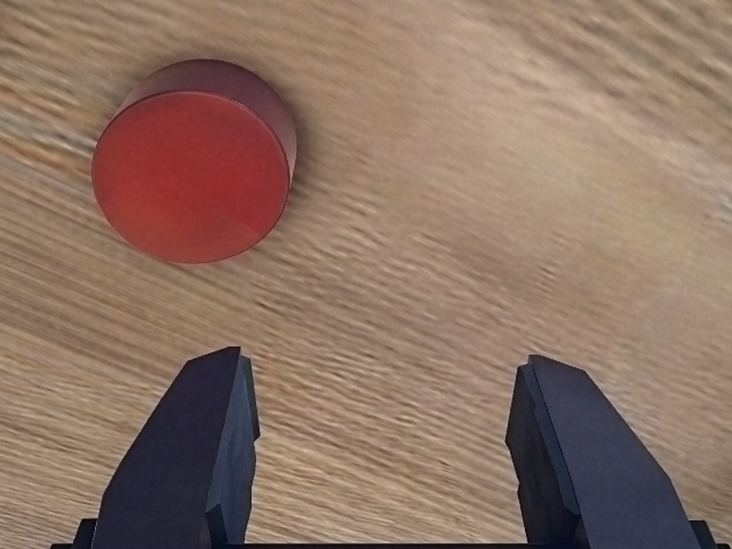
Between point column 405, row 246 and the red disc located at column 182, row 168, the distance is six centimetres.
In the depth comparison of the red disc located at column 182, row 168 and point column 681, row 350, the closer one is the red disc located at column 182, row 168.
Point column 591, row 223 lies at roughly seventeen centimetres from the camera.
Judging by eye, point column 33, row 495 is twenty-three centimetres from the camera.
The camera sees point column 556, row 320 at a depth of eighteen centimetres.
The z-distance from the camera to point column 120, row 183 is fourteen centimetres.
The camera sees point column 405, row 246 at a depth of seventeen centimetres.
